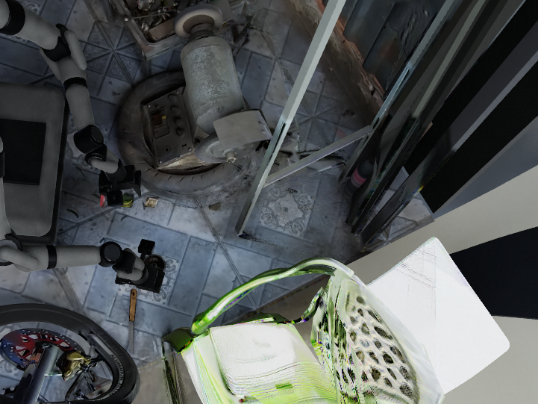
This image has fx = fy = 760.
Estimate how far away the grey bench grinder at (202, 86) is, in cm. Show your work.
True span: about 45.4 cm
Edges: (188, 6), (216, 162)
Apparent span = sqrt((216 - 188)^2 + (162 - 6)^2) = 158 px
Distance = focal length * true span / apparent span = 760 * 45.4 / 158 = 218.4 cm
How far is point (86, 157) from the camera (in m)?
2.106
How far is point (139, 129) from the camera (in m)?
2.443
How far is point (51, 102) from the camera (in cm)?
229.5
